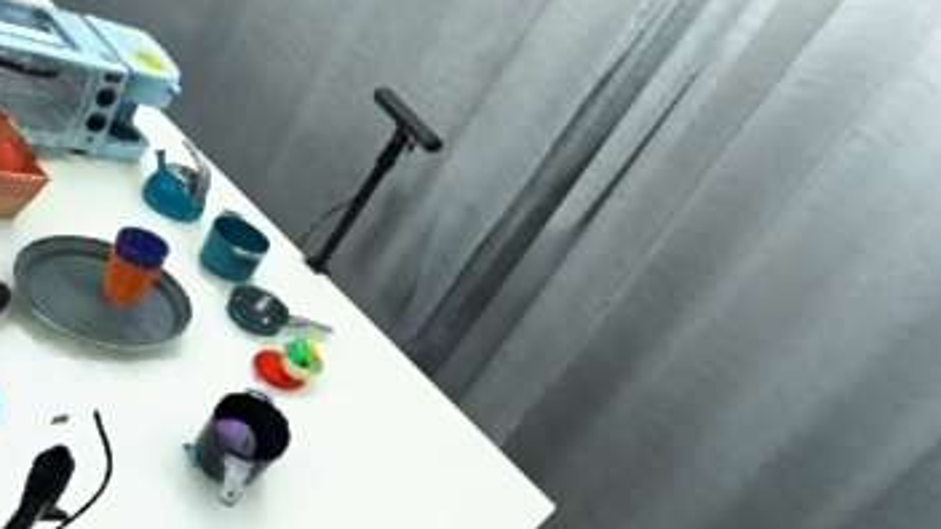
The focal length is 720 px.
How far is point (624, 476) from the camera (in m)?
1.893
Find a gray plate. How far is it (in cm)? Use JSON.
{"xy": [62, 297], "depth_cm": 108.1}
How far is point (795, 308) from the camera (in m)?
1.663
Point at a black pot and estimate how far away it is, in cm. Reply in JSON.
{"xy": [220, 466], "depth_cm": 97.0}
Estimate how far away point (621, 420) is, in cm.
187.0
